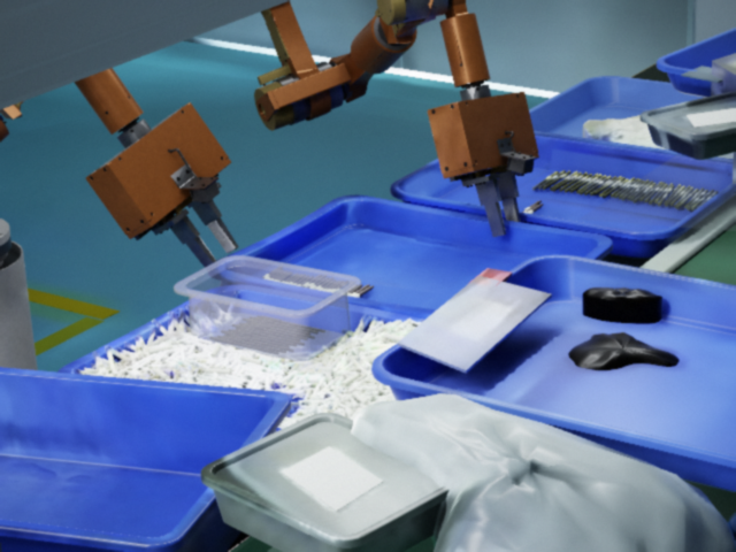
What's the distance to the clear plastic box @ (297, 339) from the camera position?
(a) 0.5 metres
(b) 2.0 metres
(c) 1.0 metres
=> (b)
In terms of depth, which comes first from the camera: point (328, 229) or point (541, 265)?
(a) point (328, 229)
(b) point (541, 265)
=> (b)
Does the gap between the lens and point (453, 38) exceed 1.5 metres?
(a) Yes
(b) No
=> (a)
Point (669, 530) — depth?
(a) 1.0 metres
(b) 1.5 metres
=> (b)
